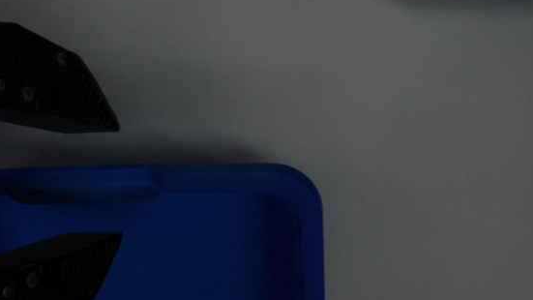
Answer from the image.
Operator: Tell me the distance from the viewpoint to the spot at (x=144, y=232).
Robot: 293 mm
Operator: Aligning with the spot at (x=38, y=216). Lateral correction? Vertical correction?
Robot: left by 87 mm and down by 25 mm
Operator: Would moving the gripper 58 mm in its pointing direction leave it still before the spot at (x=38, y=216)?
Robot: yes
